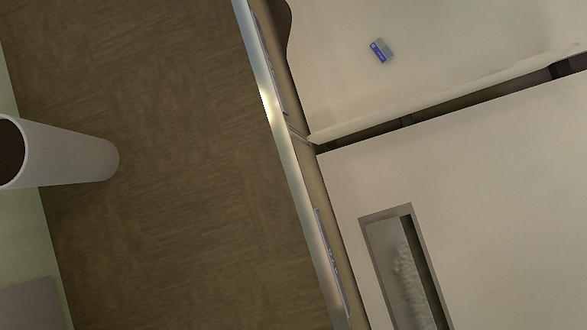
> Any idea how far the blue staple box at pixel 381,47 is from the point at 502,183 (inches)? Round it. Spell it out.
seventeen inches
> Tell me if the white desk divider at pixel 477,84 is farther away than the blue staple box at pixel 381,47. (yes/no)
no
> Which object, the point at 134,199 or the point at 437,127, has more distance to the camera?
the point at 134,199
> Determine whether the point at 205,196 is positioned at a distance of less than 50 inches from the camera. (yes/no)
no
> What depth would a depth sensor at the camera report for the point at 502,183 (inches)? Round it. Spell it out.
forty inches
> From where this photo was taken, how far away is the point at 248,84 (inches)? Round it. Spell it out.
seventy-six inches
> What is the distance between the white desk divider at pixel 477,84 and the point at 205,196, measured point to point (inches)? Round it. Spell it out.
fifty-two inches
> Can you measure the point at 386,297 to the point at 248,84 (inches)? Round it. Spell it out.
forty-six inches
